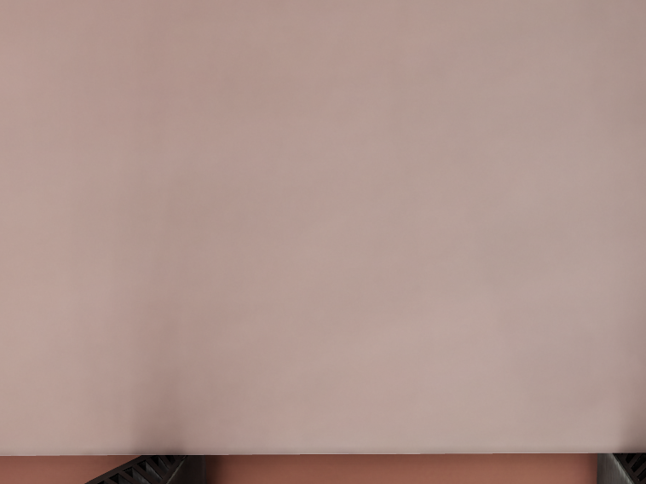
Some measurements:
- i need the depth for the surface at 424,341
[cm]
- about 14.4 cm
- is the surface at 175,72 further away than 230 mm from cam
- no
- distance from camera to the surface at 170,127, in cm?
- about 14.5 cm
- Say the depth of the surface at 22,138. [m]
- about 0.151 m
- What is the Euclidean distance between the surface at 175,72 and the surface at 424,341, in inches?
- about 3.4 in
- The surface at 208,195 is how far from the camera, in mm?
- about 146 mm
